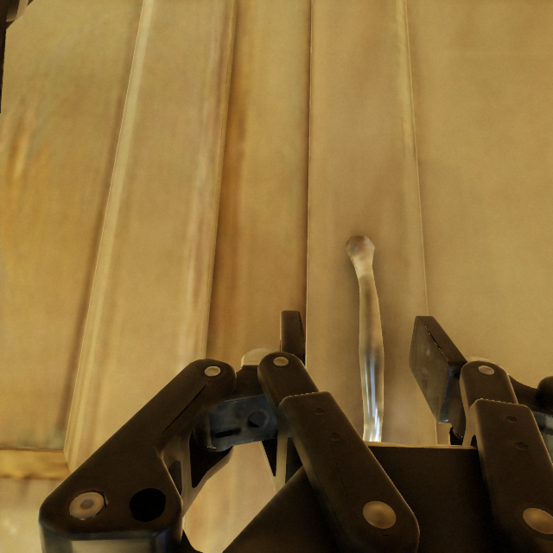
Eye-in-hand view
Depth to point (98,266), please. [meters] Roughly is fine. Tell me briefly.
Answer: The depth is 0.22 m.
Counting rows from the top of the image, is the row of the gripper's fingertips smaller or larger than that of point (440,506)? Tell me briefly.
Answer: The row number is smaller for the gripper's fingertips.
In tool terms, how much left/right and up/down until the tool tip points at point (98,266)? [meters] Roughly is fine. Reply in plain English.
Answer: 0.12 m left and 0.01 m up to line up with point (98,266).
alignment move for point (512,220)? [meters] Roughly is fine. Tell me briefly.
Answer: Shift it 0.09 m right and 0.03 m up.
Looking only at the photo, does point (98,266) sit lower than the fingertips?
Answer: No.
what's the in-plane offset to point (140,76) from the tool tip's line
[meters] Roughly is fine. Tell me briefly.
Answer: Slide 0.11 m left and 0.10 m up.
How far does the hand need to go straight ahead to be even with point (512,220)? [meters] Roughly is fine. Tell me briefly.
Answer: Point (512,220) is 0.07 m ahead.
